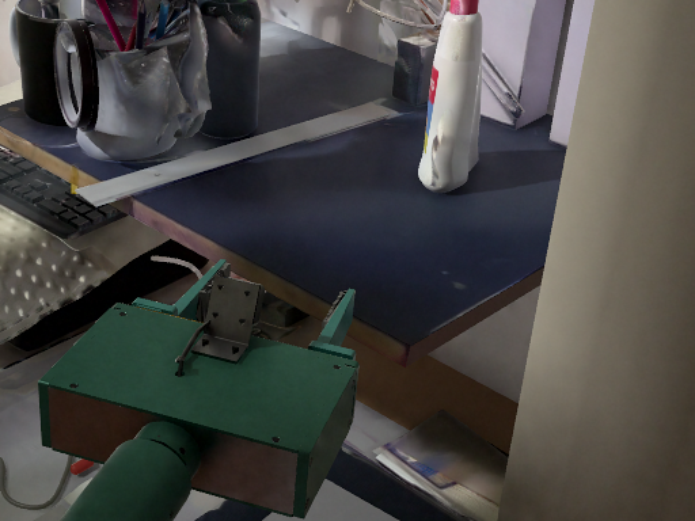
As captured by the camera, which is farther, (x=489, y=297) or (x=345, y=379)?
(x=489, y=297)

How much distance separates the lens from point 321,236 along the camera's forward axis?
2.966 feet

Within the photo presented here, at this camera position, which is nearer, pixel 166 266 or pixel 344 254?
pixel 344 254

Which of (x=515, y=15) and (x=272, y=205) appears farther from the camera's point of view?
(x=515, y=15)

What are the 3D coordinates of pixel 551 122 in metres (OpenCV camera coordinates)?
(0.205, -0.138, 1.131)

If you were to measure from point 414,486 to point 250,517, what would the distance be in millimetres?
170

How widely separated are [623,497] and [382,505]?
68.0 cm

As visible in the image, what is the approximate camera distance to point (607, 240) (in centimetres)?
42.2

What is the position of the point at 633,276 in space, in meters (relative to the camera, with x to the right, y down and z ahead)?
(0.107, 0.006, 0.423)

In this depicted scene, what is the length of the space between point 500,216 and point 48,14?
451 mm

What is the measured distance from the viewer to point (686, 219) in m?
0.41

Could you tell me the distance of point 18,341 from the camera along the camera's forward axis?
4.280 ft

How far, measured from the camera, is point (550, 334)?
0.46 m

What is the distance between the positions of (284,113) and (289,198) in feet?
0.58

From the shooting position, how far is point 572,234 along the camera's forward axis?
1.418 ft

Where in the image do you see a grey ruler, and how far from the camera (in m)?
(235, 153), 1.014 m

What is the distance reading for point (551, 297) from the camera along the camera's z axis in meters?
0.45

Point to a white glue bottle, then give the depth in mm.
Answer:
(459, 155), 970 mm

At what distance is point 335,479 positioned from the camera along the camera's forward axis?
1.16 m
